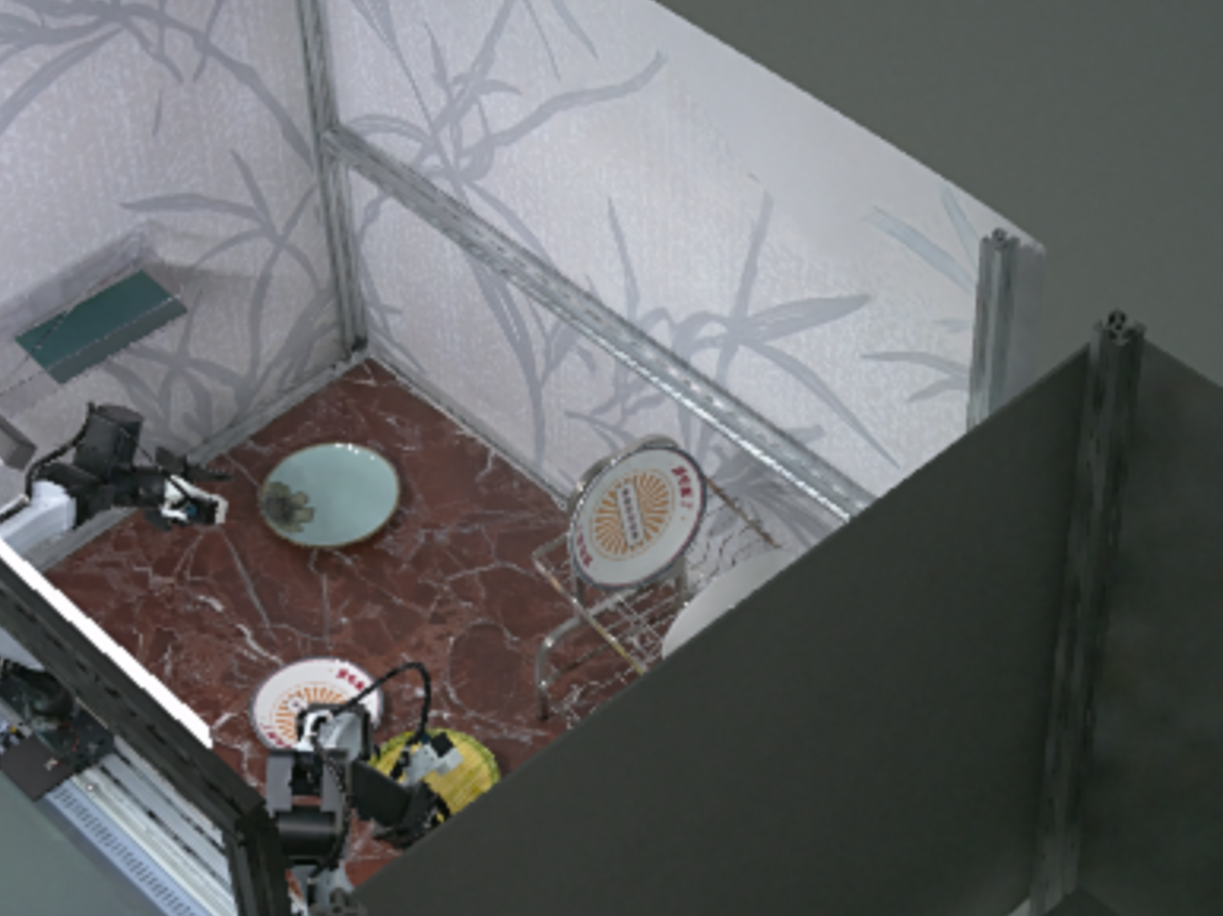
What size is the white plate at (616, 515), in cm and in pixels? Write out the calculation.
Physical span ≈ 20.4 cm
Opposite edges: (580, 576), (696, 459)
Span in the image = √((696 - 580)² + (576 - 459)²) = 165 px
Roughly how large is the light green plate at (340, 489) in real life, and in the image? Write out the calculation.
Physical span ≈ 19.6 cm
Opposite edges: (259, 496), (398, 496)
Span in the image = 398 - 259 = 139 px
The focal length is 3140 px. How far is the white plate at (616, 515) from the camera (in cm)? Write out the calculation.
Depth = focal length · physical span / span in the image = 3140 · 20.4 / 165 = 388.2 cm
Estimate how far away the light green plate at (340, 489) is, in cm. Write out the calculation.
Depth = focal length · physical span / span in the image = 3140 · 19.6 / 139 = 442.8 cm
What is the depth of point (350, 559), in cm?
436.7
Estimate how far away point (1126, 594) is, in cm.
352.5
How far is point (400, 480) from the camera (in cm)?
445.9
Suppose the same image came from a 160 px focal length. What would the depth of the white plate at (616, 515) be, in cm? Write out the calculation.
Depth = focal length · physical span / span in the image = 160 · 20.4 / 165 = 19.8 cm
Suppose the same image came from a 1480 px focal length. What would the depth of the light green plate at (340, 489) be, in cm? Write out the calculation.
Depth = focal length · physical span / span in the image = 1480 · 19.6 / 139 = 208.7 cm
